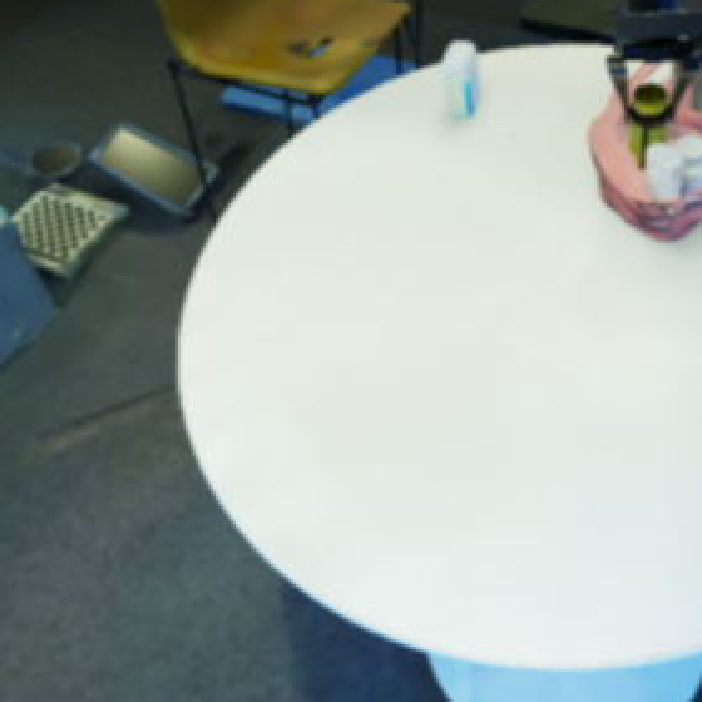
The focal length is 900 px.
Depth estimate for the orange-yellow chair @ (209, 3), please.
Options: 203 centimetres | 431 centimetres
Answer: 203 centimetres
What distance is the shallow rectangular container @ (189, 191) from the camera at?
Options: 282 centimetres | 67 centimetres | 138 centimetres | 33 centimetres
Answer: 282 centimetres
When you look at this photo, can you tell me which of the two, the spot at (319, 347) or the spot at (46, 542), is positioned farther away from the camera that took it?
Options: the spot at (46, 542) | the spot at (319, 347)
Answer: the spot at (46, 542)
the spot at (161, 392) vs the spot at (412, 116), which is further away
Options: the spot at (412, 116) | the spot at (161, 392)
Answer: the spot at (161, 392)
